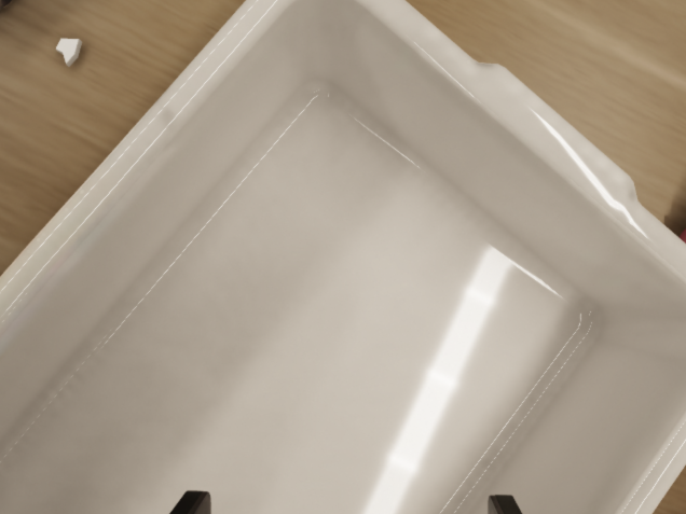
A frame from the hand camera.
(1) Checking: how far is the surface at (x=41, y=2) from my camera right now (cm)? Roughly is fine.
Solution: approx. 32 cm
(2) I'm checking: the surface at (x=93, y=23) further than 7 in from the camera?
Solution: yes
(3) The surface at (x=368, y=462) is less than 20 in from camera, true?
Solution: yes
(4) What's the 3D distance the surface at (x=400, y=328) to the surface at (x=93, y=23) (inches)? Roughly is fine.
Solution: approx. 9 in
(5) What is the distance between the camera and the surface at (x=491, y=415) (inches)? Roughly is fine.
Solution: approx. 13 in
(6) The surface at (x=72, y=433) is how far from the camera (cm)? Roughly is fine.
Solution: approx. 31 cm
